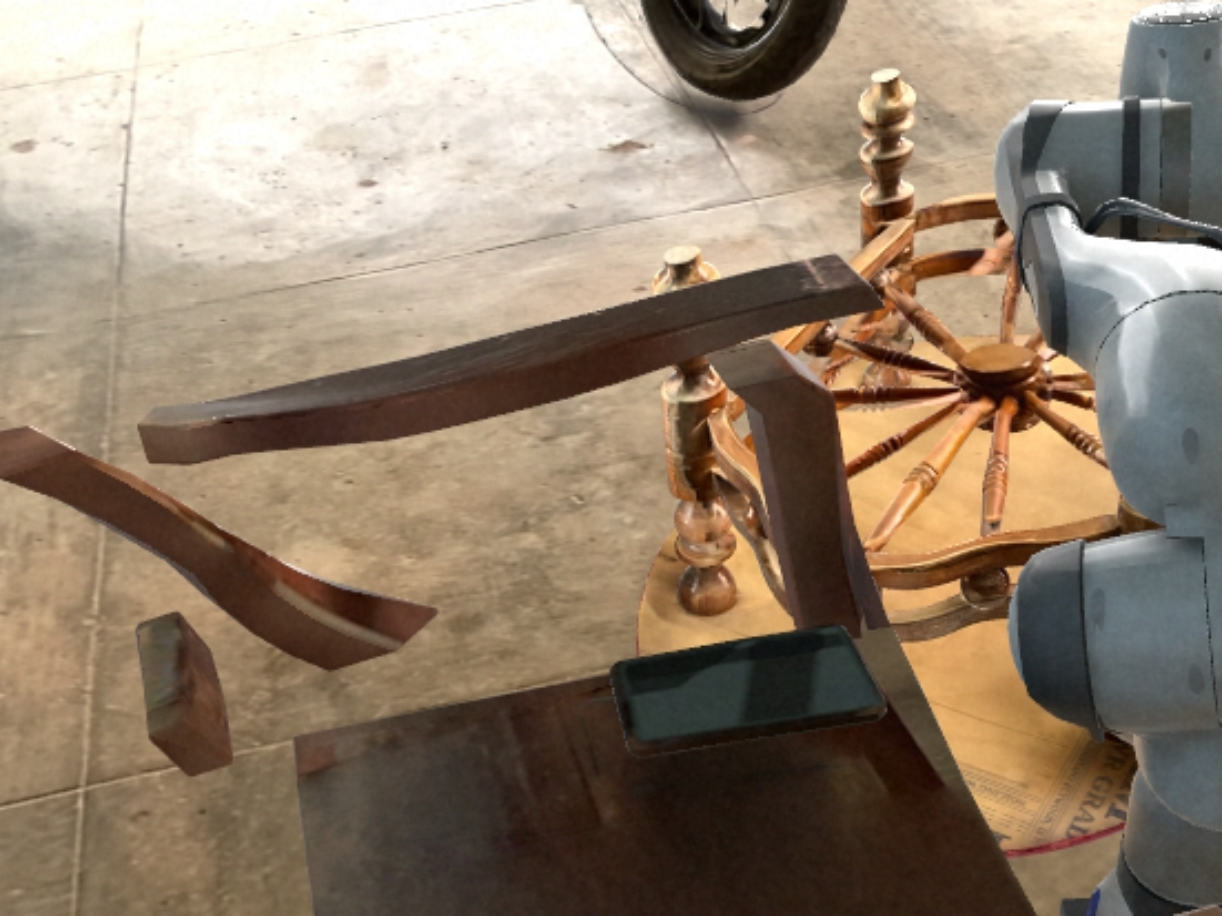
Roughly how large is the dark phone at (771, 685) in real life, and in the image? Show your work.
Physical size ~ 17.0 cm
Edges: (618, 710), (869, 670)
Apparent size = sqrt((869 - 618)**2 + (710 - 670)**2) = 254 px
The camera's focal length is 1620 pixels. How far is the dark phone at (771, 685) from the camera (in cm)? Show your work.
Depth = focal length * physical size / apparent size = 1620 * 17.0 / 254 = 108.4 cm
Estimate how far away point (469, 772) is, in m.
1.08
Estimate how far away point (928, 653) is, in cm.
172.2
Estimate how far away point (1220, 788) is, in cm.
91.9
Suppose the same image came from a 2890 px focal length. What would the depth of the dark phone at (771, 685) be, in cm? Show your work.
Depth = focal length * physical size / apparent size = 2890 * 17.0 / 254 = 193.4 cm
